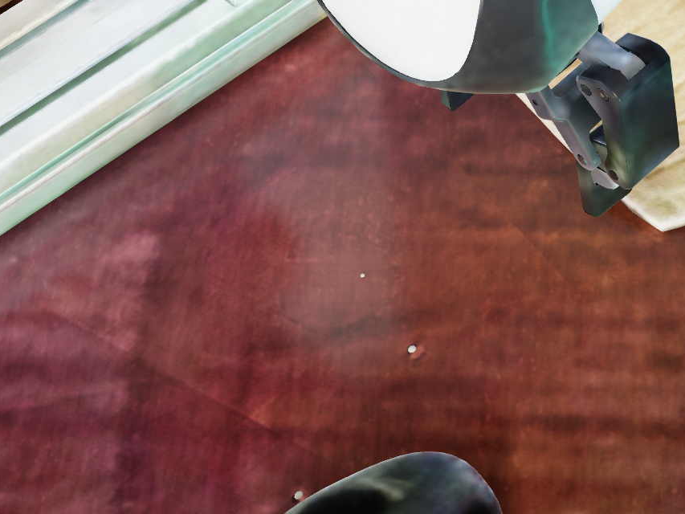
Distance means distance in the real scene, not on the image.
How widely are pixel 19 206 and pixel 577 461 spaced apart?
11.03 inches

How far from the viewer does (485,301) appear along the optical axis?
1.104 m

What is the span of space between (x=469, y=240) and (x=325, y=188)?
0.073 metres

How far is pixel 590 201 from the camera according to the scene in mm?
989

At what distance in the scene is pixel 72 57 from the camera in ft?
3.823

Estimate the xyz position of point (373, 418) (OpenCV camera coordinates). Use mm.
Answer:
(13, 67, 1067)

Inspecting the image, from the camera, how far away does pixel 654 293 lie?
109.9cm

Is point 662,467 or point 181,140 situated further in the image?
point 181,140

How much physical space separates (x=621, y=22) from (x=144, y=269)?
0.837ft

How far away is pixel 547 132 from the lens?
1167mm

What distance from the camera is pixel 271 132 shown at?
1182 mm

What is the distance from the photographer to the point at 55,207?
1.162m

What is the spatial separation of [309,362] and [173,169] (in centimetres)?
13.3

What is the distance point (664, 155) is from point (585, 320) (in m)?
0.159

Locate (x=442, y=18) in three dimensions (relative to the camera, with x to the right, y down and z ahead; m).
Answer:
(0.027, -0.065, 0.700)

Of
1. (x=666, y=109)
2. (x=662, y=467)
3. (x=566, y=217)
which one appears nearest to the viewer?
(x=666, y=109)

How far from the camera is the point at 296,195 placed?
3.787 ft

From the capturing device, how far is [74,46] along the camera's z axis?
1170mm

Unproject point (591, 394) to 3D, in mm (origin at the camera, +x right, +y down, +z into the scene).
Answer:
(103, 57, 1066)

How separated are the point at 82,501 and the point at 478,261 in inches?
8.01

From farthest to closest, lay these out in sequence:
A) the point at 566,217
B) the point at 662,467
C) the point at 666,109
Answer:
the point at 566,217
the point at 662,467
the point at 666,109

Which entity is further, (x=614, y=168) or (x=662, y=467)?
(x=662, y=467)
